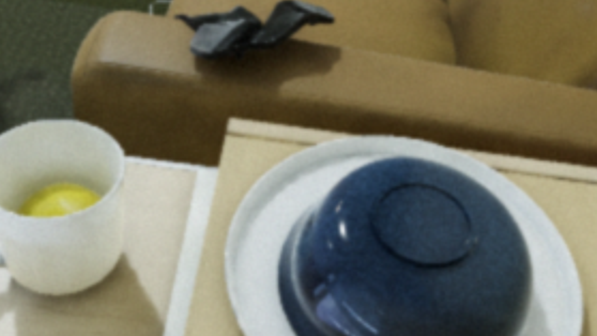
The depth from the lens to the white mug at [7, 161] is 542 mm.
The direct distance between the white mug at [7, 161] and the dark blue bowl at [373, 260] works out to 262 mm.
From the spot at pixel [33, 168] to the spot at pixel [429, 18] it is 885 mm.
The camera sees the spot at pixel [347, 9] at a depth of 1267 mm.
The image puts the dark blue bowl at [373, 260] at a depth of 477 mm.
